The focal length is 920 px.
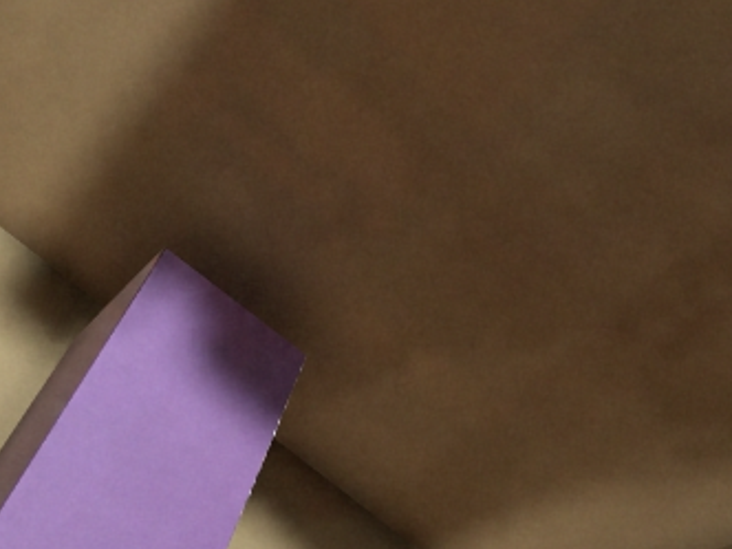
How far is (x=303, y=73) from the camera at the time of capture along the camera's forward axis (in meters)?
0.16

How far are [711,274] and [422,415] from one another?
0.239ft

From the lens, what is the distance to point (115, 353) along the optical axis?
0.531 ft

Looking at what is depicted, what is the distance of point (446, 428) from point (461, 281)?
0.149ft

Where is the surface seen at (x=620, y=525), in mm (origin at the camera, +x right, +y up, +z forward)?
(57, -57, 221)

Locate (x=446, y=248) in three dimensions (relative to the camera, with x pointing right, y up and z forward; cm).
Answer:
(1.5, 0.5, 18.1)

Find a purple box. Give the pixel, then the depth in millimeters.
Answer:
(179, 395), 167 millimeters

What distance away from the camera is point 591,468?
0.693 ft

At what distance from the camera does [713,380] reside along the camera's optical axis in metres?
0.19

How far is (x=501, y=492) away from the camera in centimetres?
22.5

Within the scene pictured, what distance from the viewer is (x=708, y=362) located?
183 millimetres

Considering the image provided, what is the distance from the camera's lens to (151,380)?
0.16 metres

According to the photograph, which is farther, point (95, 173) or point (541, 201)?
point (95, 173)

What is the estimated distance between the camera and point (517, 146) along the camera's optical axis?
16.3 cm

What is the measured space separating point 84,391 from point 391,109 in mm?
73

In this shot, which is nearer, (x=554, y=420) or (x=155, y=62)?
(x=155, y=62)

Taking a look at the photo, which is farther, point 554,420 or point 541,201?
point 554,420

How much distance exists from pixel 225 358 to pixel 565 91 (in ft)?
0.26
